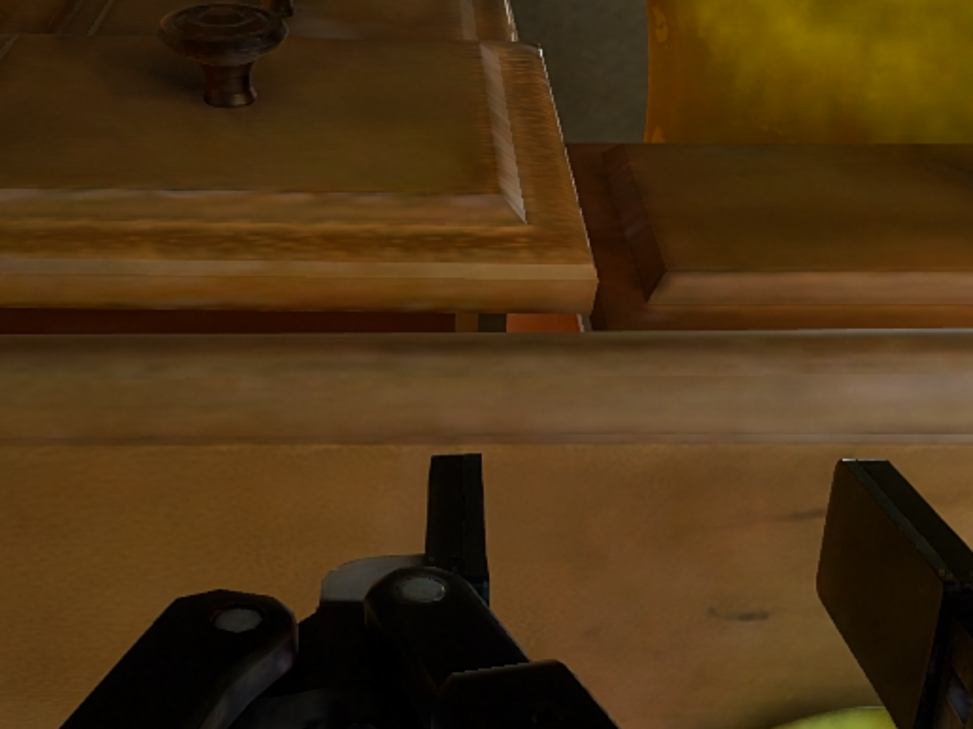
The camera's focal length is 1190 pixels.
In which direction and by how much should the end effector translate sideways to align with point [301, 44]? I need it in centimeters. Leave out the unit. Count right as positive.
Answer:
-6.8
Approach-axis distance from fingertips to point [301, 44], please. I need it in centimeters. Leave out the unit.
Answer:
21.4
